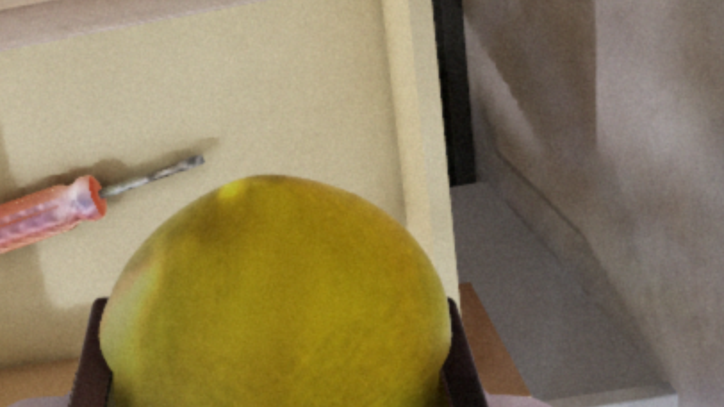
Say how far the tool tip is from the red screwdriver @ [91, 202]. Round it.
Roughly 36 cm
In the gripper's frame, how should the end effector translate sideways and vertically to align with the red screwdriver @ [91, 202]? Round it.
Left: 9 cm, down: 14 cm
